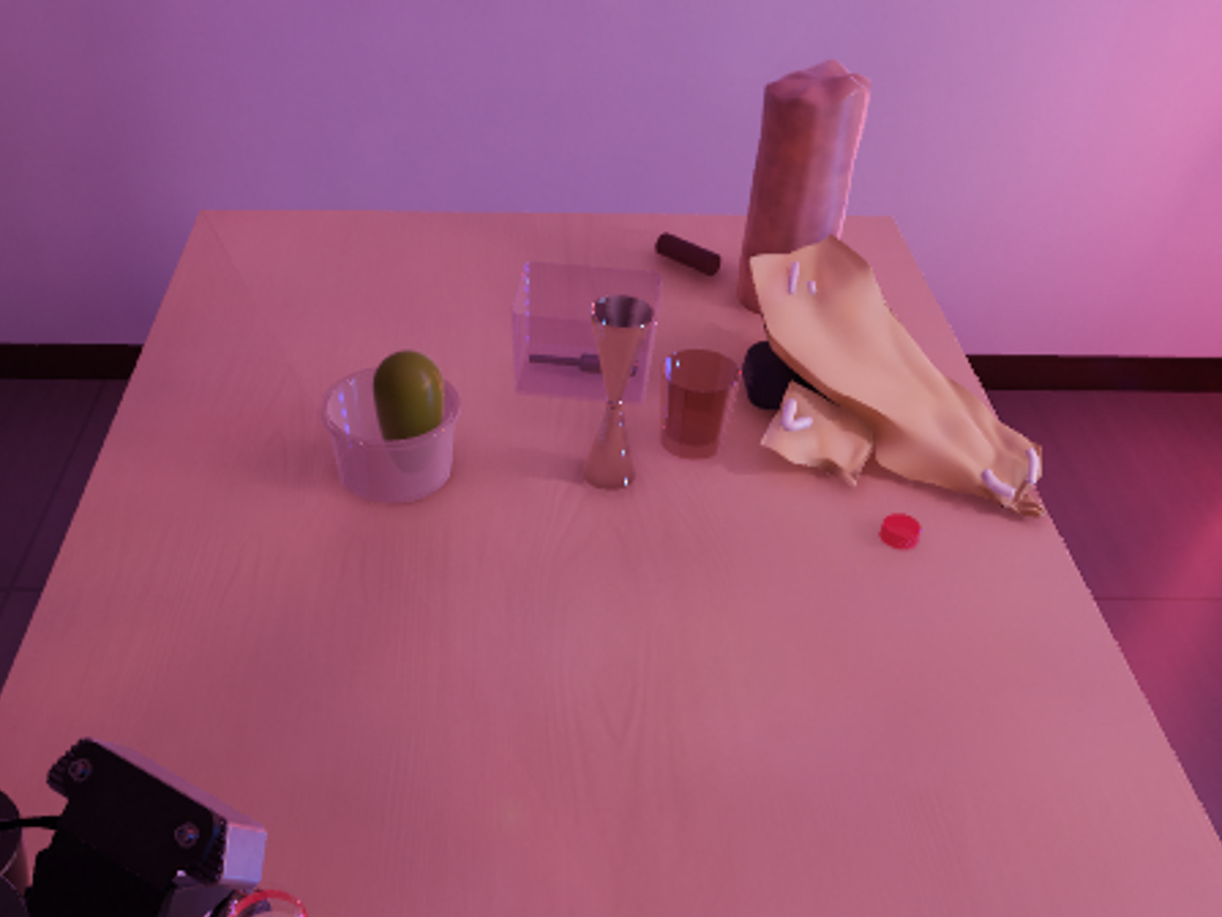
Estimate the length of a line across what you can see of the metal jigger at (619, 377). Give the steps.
Actual span ≈ 16.4 cm
Edge pixels: (615, 490), (622, 295)
Apparent span = √((622 − 615)² + (490 − 295)²) = 195 px
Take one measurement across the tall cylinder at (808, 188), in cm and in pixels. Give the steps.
Actual span ≈ 9.0 cm
Edge pixels: (753, 180), (848, 194)
Apparent span = √((848 − 753)² + (194 − 180)²) = 96 px
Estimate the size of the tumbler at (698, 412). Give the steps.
Actual span ≈ 9.5 cm
Edge pixels: (697, 458), (701, 349)
Apparent span = √((701 − 697)² + (458 − 349)²) = 109 px
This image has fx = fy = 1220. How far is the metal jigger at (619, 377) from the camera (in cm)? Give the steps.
Distance from the camera = focal length × actual span ÷ apparent span = 1220 × 16.4 ÷ 195 = 102.6 cm
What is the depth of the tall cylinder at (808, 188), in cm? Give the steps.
Distance from the camera = focal length × actual span ÷ apparent span = 1220 × 9.0 ÷ 96 = 114.4 cm
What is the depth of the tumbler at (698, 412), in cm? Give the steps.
Distance from the camera = focal length × actual span ÷ apparent span = 1220 × 9.5 ÷ 109 = 106.3 cm
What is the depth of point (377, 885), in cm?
73.6
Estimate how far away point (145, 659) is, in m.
0.873
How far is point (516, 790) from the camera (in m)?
0.792
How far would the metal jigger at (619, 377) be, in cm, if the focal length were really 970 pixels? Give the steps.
Distance from the camera = focal length × actual span ÷ apparent span = 970 × 16.4 ÷ 195 = 81.6 cm
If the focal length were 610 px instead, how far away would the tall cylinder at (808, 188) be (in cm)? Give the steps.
Distance from the camera = focal length × actual span ÷ apparent span = 610 × 9.0 ÷ 96 = 57.2 cm
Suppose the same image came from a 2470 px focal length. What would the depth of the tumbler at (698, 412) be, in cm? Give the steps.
Distance from the camera = focal length × actual span ÷ apparent span = 2470 × 9.5 ÷ 109 = 215.3 cm
